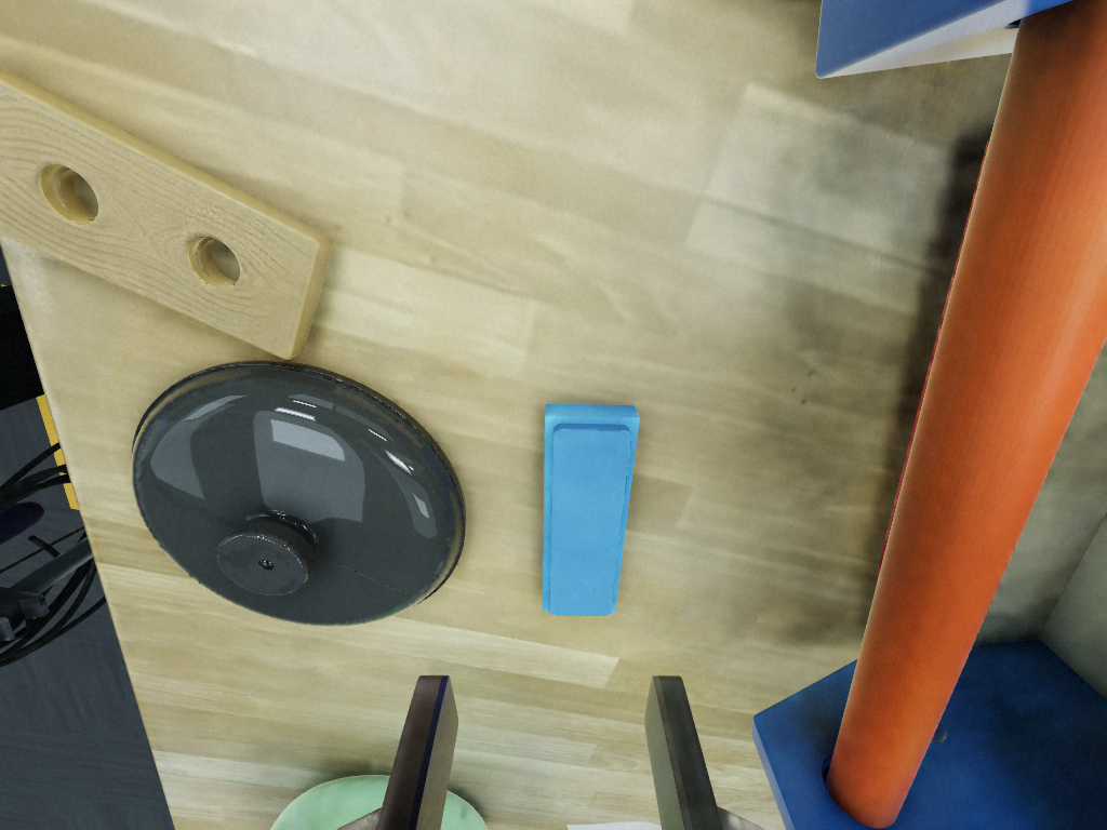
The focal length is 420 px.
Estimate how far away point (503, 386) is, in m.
0.15
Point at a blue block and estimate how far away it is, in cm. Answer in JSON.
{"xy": [603, 434], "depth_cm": 13.8}
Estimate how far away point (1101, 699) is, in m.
0.16
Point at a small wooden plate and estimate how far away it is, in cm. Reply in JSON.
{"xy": [135, 235], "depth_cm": 11.6}
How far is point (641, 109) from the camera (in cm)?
11.0
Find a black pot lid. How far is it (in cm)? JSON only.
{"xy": [321, 468], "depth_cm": 14.2}
